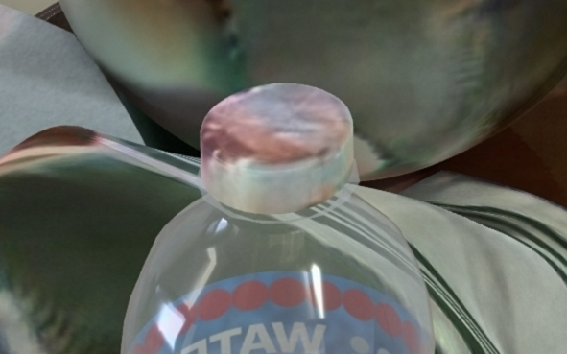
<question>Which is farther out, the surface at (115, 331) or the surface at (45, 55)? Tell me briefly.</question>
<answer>Probably the surface at (45, 55).</answer>
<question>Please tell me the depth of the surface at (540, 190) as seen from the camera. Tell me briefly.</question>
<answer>About 25.5 inches from the camera.</answer>
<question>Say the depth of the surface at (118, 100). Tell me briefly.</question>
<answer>23.7 inches from the camera.</answer>
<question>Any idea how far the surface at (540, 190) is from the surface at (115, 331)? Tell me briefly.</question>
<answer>Estimated: 10.4 inches.</answer>
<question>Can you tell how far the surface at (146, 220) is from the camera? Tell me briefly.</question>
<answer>The surface at (146, 220) sits about 18.1 inches away.</answer>
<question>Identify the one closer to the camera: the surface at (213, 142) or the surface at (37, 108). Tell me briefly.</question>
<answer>The surface at (213, 142) is closest.</answer>
